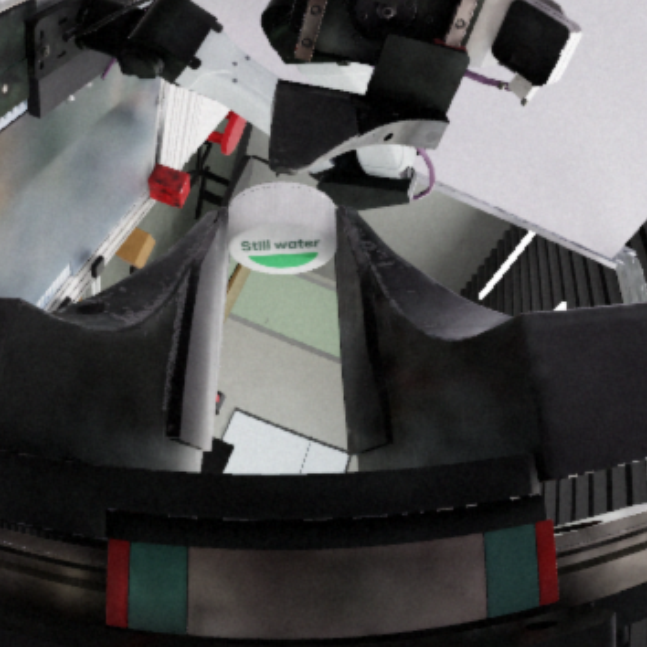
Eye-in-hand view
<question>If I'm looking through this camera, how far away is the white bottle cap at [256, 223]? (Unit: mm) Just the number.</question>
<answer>130</answer>
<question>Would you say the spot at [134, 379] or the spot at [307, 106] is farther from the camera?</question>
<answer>spot at [307, 106]</answer>
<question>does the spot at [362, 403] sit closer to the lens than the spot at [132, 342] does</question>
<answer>nope</answer>
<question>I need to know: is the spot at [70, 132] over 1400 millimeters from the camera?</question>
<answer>nope</answer>
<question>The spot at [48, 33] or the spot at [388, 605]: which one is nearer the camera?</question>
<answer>spot at [388, 605]</answer>
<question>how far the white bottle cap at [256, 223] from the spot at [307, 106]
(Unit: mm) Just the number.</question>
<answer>133</answer>
